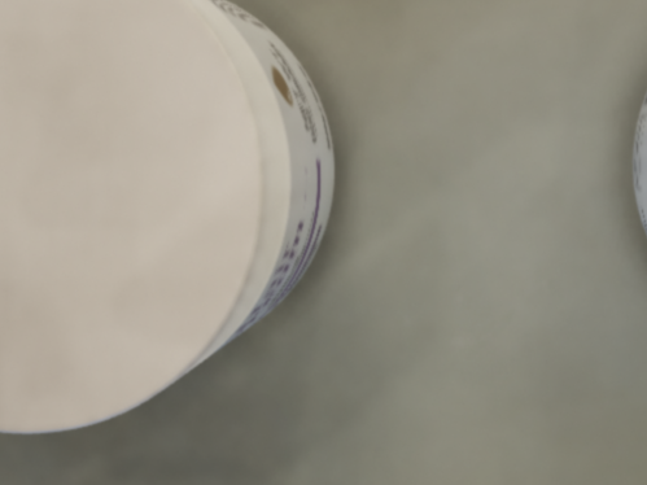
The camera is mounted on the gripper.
range to the spot at pixel (161, 196) - 21.0 centimetres.
d(the spot at pixel (282, 157), the spot at pixel (53, 34)) - 5.0 centimetres.
Euclidean the spot at pixel (166, 304)–the spot at pixel (161, 196) - 2.1 centimetres.
the spot at pixel (29, 149) z-depth - 21.4 centimetres.
